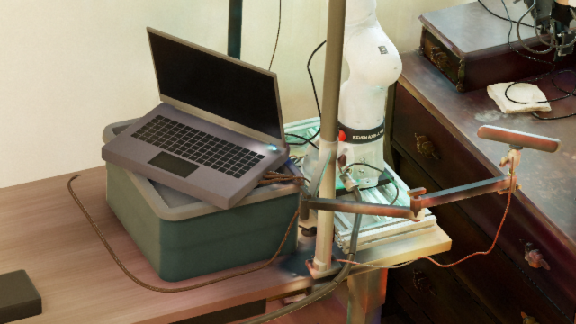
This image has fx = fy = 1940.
Estimate how far from the lens the laptop located at [206, 145] is. [m]
Approx. 4.43 meters.
Need to know if the surface at [412, 315] is further from the camera than the surface at [312, 244].
Yep.
Roughly how far is the laptop located at [206, 145] from the folded cloth located at [498, 94] in the actual scene in m?
Approx. 0.95 meters.
How far from the camera would you say the surface at [333, 111] is in m?
Approx. 4.18 meters.
what depth is the folded cloth located at [498, 94] at
[m]
Approx. 5.02 meters.
As seen in the photo, which lies farther from the camera: the surface at [525, 96] or the surface at [321, 222]?
The surface at [525, 96].
